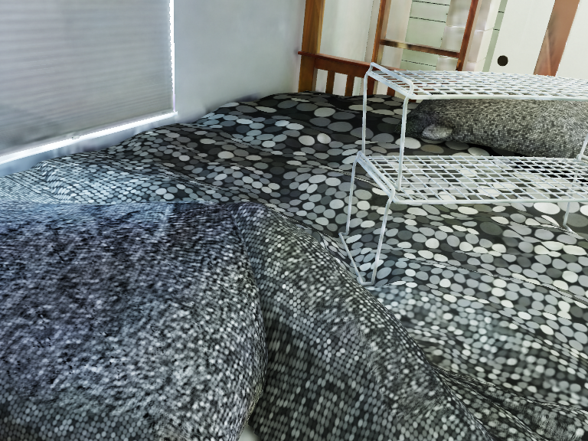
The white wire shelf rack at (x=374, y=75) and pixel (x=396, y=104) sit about 115 centimeters from each other.
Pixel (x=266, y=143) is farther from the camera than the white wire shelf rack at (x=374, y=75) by 61 centimeters.
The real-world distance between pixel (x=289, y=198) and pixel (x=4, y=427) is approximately 84 centimeters.
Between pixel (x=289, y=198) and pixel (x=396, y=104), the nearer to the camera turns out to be pixel (x=289, y=198).
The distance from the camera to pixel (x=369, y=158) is 110 centimeters.
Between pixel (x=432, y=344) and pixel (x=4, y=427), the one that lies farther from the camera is pixel (x=432, y=344).
